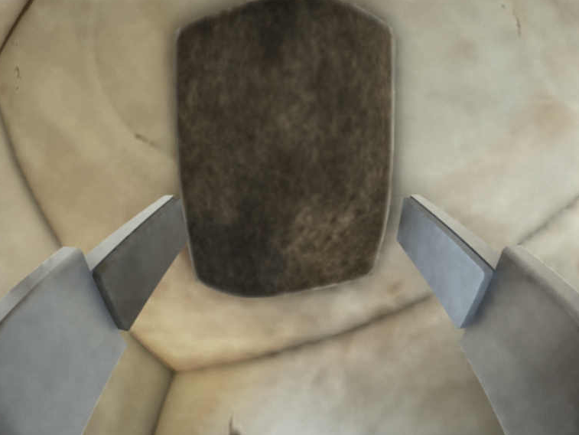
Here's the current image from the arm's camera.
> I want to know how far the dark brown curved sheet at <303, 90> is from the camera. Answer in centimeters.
8 cm
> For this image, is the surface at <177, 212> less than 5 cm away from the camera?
No
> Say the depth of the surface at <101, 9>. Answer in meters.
0.08 m
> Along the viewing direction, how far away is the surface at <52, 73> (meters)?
0.09 m
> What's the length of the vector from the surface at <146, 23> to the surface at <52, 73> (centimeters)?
8 cm
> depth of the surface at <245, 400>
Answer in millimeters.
137 mm
